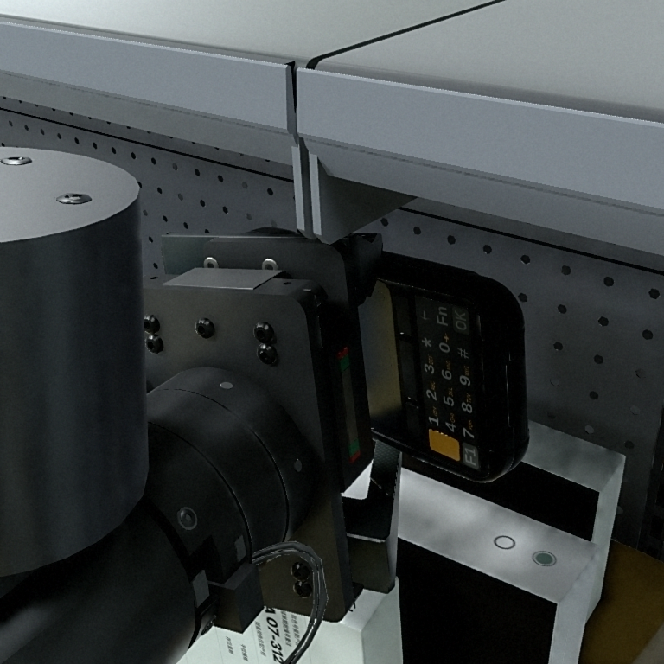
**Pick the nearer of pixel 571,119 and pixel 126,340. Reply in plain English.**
Between pixel 571,119 and pixel 126,340, the lens is nearest to pixel 571,119.

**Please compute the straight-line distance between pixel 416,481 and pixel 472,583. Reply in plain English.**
Pixel 416,481 and pixel 472,583 sit about 6.2 cm from each other.

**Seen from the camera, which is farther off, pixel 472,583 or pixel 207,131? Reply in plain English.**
Of pixel 472,583 and pixel 207,131, the camera is farther from pixel 472,583.

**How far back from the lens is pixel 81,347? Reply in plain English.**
Pixel 81,347 appears at a camera distance of 13.4 cm.

